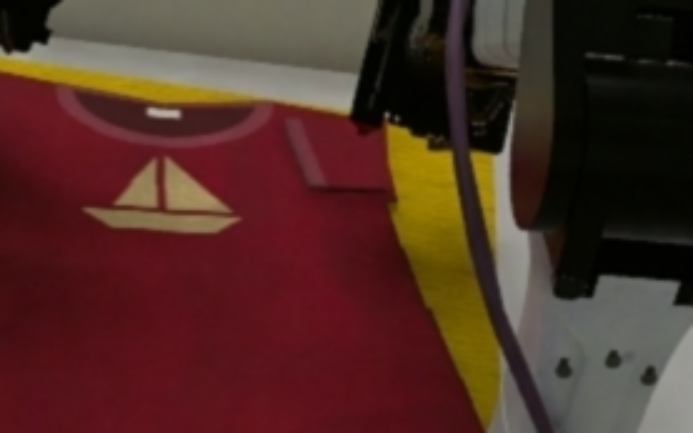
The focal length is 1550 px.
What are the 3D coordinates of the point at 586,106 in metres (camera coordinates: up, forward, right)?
(0.037, 0.519, 0.079)

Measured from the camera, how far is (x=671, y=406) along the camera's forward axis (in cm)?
107.4

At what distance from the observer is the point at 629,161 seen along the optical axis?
1.695 feet

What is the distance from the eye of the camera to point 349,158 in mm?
1101

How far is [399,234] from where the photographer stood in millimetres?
1047

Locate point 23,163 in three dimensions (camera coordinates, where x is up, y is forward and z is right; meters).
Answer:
(0.036, 1.039, -0.219)

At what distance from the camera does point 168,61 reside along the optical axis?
1.396 metres

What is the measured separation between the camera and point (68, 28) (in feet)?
4.599

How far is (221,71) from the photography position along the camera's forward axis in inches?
54.89

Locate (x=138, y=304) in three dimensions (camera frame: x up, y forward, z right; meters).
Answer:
(-0.053, 0.932, -0.126)

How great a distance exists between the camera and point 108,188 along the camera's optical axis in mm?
1034

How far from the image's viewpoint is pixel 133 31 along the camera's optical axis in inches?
55.26

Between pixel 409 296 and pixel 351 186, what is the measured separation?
0.118m
